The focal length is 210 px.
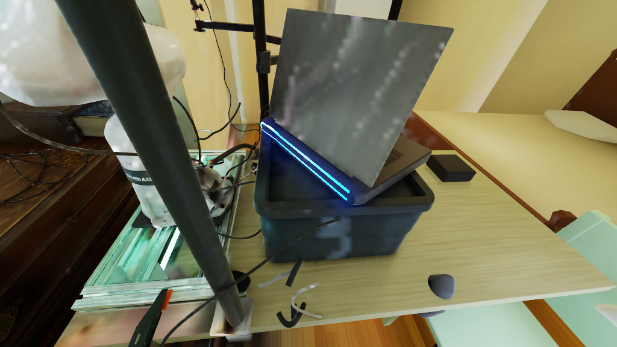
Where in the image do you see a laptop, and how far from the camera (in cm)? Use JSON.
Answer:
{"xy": [370, 98], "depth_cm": 33.0}

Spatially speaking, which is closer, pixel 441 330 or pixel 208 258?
pixel 208 258

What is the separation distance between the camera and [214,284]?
0.26 m

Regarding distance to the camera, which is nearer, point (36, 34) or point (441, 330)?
point (36, 34)

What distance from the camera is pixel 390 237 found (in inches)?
18.34

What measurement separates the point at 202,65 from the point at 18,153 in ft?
3.54

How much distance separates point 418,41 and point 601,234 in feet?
2.85

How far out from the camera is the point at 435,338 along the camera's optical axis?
0.72 metres

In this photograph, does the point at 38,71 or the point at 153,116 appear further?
the point at 38,71

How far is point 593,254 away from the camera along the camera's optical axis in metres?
0.62

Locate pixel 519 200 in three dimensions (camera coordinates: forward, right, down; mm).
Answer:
(1029, 1055, 137)

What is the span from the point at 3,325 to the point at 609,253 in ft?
5.06

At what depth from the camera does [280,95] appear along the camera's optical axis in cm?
50.2

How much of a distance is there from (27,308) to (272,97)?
0.81 meters

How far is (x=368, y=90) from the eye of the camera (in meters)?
0.33

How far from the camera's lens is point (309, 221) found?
1.284 feet

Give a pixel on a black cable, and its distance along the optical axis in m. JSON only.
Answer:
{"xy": [15, 168], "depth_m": 0.555}

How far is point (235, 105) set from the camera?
258.4cm

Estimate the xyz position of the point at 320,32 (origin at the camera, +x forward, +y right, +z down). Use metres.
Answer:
(0.386, 0.022, -0.265)
